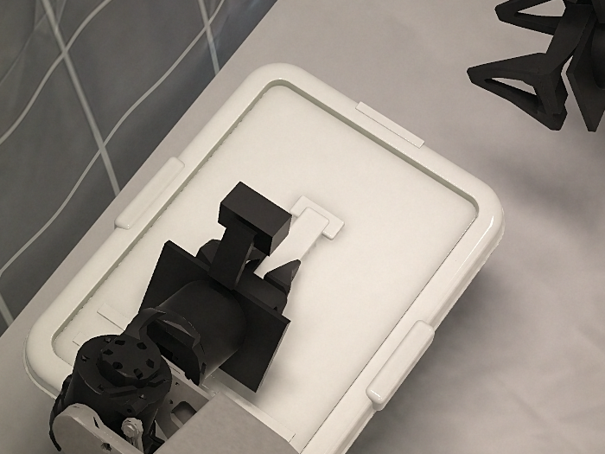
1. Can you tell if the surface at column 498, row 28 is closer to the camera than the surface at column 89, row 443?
no
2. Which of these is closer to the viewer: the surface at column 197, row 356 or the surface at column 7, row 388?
the surface at column 197, row 356
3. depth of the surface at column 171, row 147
1.48 m
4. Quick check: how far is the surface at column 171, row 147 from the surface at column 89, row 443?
0.54 m
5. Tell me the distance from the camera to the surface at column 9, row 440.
1.36 m
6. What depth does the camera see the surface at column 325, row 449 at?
1.13 m
